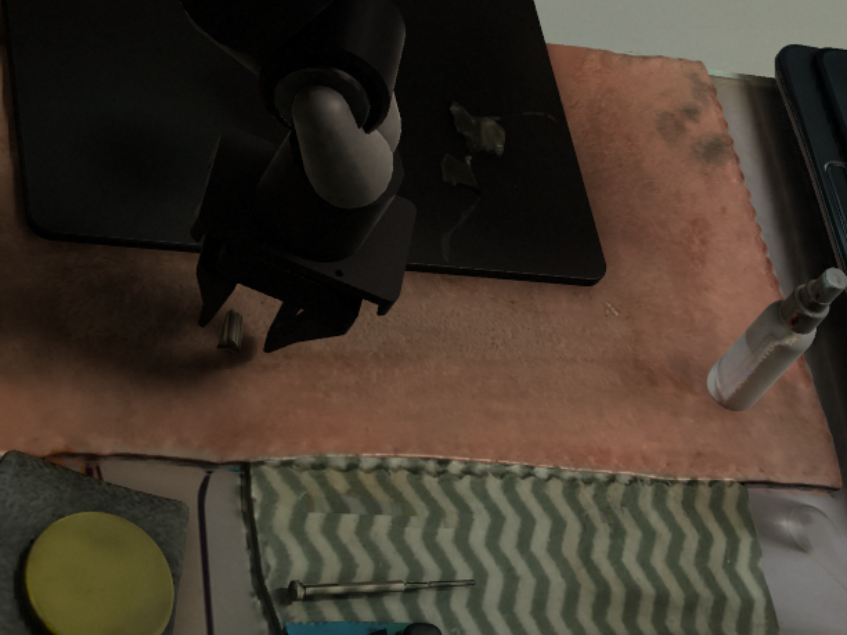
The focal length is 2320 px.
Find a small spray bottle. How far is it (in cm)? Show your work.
Pixel: (760, 353)
Endpoints: (737, 339), (779, 377)
Size in the image = sqrt((779 - 737)^2 + (377 - 339)^2) = 57 px
Real size ≈ 3.0 cm
Depth = focal length * real size / size in the image = 2320 * 3.0 / 57 = 122.1 cm
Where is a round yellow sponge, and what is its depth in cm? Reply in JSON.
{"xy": [80, 576], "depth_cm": 104.9}
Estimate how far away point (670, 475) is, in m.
1.235
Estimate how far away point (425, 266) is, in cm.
124.5
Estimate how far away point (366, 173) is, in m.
1.025
